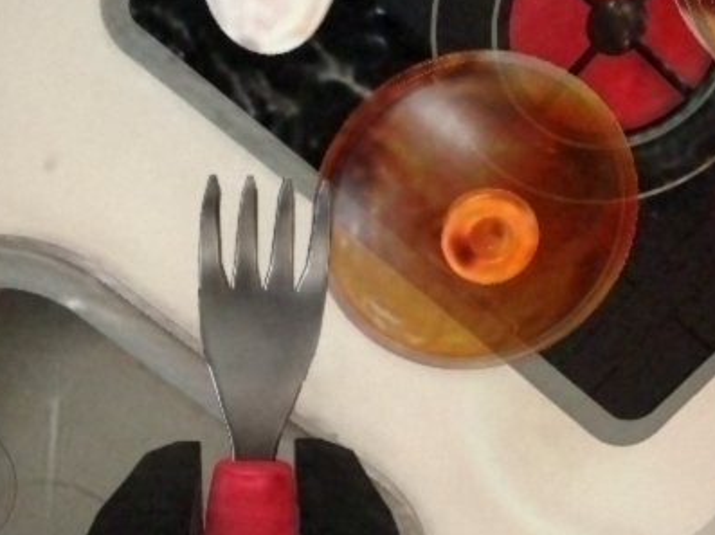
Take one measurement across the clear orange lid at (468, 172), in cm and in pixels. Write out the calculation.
True size ≈ 8.4 cm
Edges: (441, 56), (512, 361)
Size in pixels = √((512 - 441)² + (361 - 56)²) = 313 px
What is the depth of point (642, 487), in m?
0.285
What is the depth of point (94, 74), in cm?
24.2
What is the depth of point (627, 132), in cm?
24.4
